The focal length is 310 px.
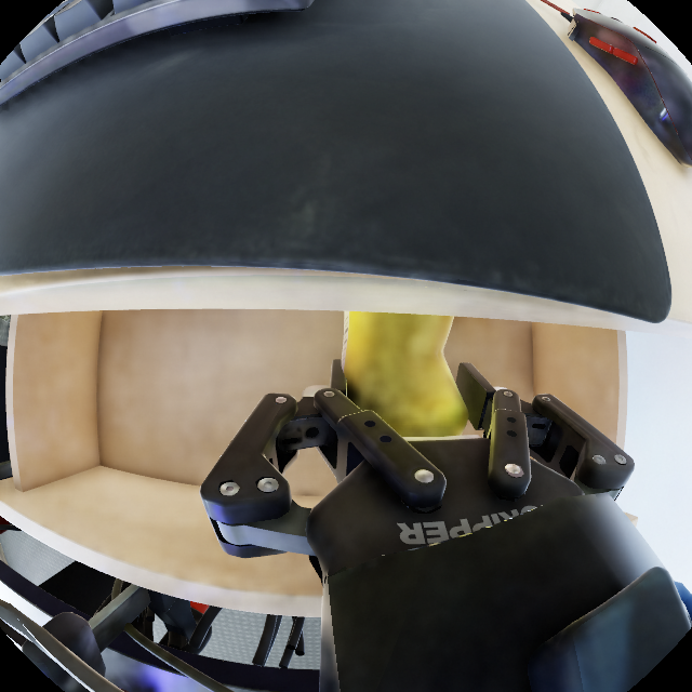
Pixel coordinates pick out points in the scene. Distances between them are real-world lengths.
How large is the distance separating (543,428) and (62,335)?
292 mm

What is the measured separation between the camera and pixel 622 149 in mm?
54

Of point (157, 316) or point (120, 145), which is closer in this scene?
point (120, 145)

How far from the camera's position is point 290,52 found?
0.05m

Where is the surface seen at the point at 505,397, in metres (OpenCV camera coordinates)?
(0.068, 0.022, 0.117)

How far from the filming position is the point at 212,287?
2.11 inches

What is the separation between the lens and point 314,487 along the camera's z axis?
0.19 m

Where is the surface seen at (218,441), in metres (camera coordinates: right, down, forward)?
(-0.088, 0.066, 0.194)

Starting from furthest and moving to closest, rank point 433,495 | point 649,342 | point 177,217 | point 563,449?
point 649,342 → point 563,449 → point 433,495 → point 177,217

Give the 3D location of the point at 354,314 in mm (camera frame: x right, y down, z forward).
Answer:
(4, -16, 149)

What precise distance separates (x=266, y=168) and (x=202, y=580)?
13.5 cm

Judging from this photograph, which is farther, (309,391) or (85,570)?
(85,570)

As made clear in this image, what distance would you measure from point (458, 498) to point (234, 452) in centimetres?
6.4

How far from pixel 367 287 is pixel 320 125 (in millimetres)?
32

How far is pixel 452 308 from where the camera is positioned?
6.8 centimetres

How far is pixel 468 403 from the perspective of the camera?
0.482ft

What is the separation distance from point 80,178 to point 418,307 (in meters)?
0.09

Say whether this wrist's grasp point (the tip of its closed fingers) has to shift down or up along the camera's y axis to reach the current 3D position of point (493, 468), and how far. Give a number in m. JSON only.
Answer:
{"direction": "down", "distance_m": 0.018}

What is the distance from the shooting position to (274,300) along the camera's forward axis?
0.210ft

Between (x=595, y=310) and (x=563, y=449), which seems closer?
(x=595, y=310)

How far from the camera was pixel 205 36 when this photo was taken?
0.164 feet

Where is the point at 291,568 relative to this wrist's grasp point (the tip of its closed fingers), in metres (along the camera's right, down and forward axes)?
(-0.054, 0.079, -0.066)

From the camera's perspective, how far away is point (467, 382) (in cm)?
15.0

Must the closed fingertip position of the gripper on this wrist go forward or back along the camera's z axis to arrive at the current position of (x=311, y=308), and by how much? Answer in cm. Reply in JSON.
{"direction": "back", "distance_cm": 9.9}

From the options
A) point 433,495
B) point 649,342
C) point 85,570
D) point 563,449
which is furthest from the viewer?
point 649,342

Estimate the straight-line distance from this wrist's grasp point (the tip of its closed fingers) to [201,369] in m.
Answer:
0.13

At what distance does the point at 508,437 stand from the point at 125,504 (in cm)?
20.1
